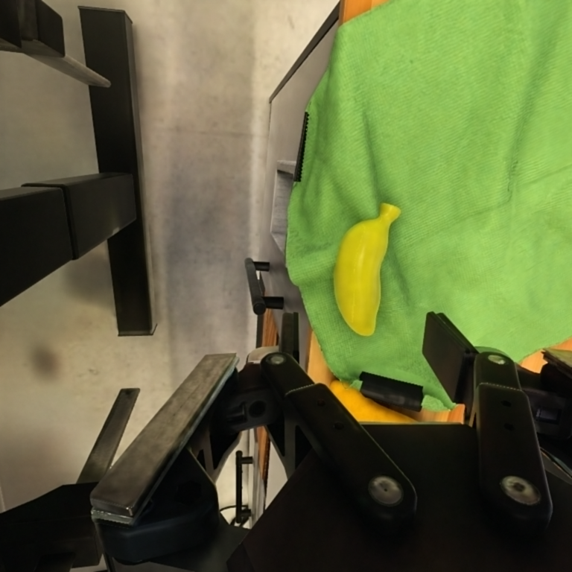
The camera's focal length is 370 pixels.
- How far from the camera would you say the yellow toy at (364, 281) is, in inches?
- 9.4 inches.
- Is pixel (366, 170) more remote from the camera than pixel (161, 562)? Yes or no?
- Yes.
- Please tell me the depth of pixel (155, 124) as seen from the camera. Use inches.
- It's roughly 28.8 inches from the lens.
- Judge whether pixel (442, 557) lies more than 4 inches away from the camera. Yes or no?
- No.
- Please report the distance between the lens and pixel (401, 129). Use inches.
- I'd estimate 9.5 inches.
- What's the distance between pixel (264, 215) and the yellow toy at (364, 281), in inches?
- My estimate is 20.3 inches.
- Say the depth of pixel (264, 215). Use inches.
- Estimated at 28.6 inches.
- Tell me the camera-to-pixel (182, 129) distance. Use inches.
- Roughly 29.2 inches from the viewpoint.
